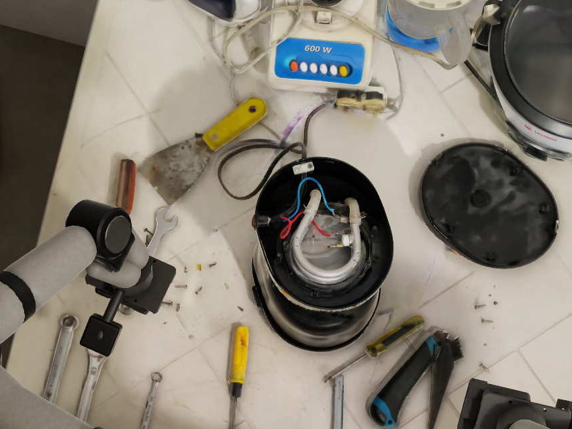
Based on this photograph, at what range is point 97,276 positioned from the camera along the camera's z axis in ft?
8.577

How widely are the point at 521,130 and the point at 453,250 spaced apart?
185mm

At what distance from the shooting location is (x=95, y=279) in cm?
271.3

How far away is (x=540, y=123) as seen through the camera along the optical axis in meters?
2.758

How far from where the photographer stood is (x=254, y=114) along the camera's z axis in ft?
9.620

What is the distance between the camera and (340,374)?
2.848 m

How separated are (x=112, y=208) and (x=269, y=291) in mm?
333

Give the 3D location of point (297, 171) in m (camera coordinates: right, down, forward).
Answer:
(0.014, -0.054, 2.678)

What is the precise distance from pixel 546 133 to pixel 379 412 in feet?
1.407

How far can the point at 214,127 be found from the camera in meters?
2.928

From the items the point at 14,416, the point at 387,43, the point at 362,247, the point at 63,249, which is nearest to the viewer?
the point at 14,416

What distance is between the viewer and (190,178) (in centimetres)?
291.3

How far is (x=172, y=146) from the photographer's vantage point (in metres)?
2.926

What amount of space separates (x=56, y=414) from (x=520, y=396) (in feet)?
1.741

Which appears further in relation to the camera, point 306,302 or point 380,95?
point 380,95

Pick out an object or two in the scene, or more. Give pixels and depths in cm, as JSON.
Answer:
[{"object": "silver wrench", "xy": [160, 233], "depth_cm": 288.9}, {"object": "black base cover", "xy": [472, 182], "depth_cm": 291.5}, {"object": "cream power cord", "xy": [363, 26], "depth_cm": 287.4}, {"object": "white rice cooker", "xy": [556, 135], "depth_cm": 275.6}, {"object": "disassembled black appliance", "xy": [302, 246], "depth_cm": 266.1}]

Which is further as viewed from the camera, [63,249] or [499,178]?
[499,178]

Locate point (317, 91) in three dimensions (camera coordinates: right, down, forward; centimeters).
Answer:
(4.4, -17.0, 295.0)
